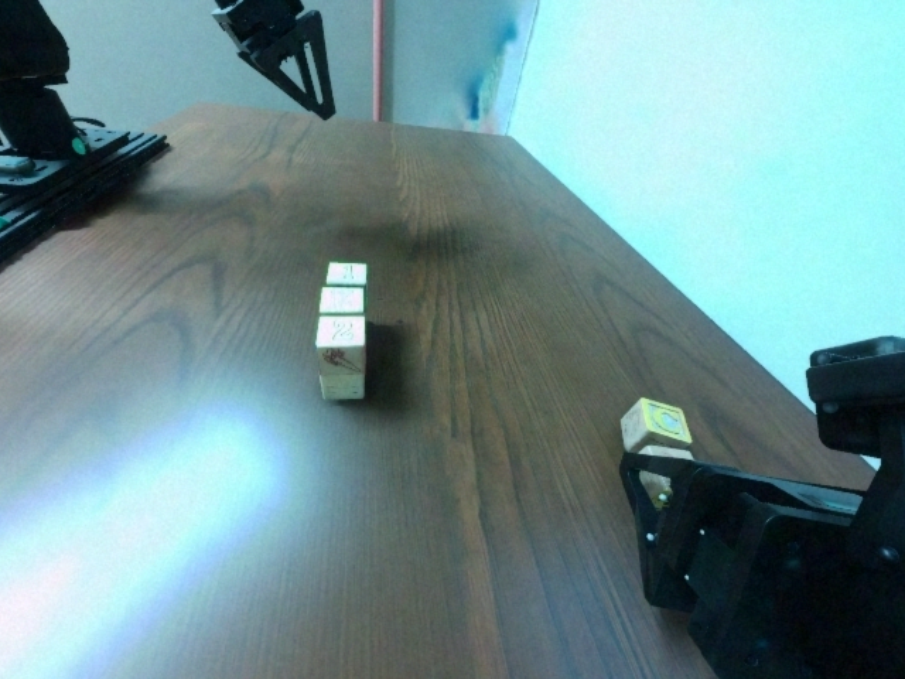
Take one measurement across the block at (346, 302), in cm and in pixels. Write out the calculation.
True span ≈ 2.9 cm
Edge pixels: (321, 302), (363, 302)
Apparent span = 363 − 321 = 42 px
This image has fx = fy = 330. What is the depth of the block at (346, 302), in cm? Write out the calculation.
Depth = focal length × true span ÷ apparent span = 330 × 2.9 ÷ 42 = 22.8 cm
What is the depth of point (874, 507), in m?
0.104
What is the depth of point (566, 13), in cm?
80.5
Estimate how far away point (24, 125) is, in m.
0.353
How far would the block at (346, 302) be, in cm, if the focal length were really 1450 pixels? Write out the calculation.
Depth = focal length × true span ÷ apparent span = 1450 × 2.9 ÷ 42 = 100.1 cm
